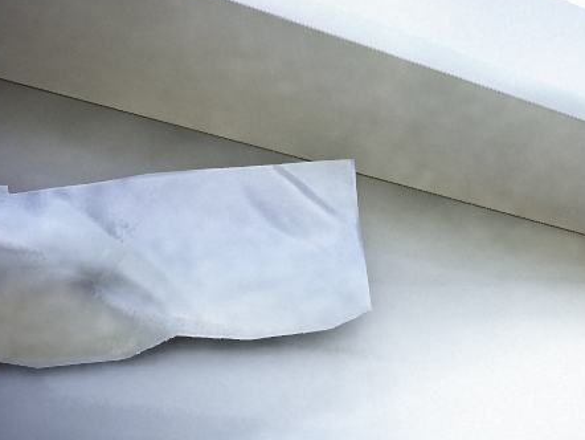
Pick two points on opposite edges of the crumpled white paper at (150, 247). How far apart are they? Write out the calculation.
Actual span ≈ 7.9 cm
Endpoints: (146, 173), (157, 344)
Span in the image = √((157 − 146)² + (344 − 173)²) = 171 px
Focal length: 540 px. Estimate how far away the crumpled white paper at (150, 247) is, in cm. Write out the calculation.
Distance from the camera = focal length × actual span ÷ span in the image = 540 × 7.9 ÷ 171 = 24.9 cm
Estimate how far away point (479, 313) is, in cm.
33.8
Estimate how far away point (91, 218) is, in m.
0.236
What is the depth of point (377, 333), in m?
0.307
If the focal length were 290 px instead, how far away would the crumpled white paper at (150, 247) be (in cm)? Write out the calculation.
Distance from the camera = focal length × actual span ÷ span in the image = 290 × 7.9 ÷ 171 = 13.4 cm
